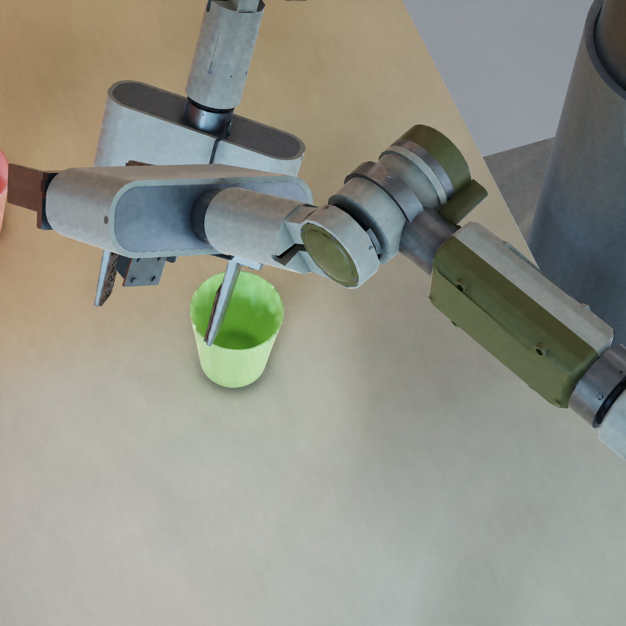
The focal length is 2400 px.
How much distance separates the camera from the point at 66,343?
78.05 inches

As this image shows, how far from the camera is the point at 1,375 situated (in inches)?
77.27

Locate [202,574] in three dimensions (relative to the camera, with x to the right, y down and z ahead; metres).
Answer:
(-0.087, 0.205, 1.883)

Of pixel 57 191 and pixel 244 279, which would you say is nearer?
pixel 57 191

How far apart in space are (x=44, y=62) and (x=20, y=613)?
53.0 cm

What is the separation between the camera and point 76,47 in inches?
84.23

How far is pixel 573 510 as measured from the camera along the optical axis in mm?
1934

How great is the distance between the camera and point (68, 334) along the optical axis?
1.987 m

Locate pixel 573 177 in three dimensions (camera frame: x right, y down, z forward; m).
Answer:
(0.221, -0.115, 2.037)

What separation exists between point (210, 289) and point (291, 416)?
0.125 meters

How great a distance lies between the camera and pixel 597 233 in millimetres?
2064

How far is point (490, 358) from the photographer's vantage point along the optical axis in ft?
6.567

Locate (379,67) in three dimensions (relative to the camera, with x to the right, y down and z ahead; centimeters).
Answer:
(5.9, -22.0, 215.0)

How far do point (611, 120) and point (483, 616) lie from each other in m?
0.412

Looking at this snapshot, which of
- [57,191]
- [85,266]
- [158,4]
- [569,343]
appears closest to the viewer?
[569,343]

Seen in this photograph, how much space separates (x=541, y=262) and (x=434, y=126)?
16.3 centimetres

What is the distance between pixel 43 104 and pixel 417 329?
0.391m

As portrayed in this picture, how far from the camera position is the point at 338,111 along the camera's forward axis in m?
2.122

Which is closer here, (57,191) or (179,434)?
(57,191)

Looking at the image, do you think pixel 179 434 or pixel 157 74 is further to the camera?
pixel 157 74

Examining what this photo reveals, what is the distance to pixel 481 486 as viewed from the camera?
1939 mm

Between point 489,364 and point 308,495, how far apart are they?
0.197 metres

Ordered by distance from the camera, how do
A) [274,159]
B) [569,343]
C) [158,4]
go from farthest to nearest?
1. [158,4]
2. [274,159]
3. [569,343]
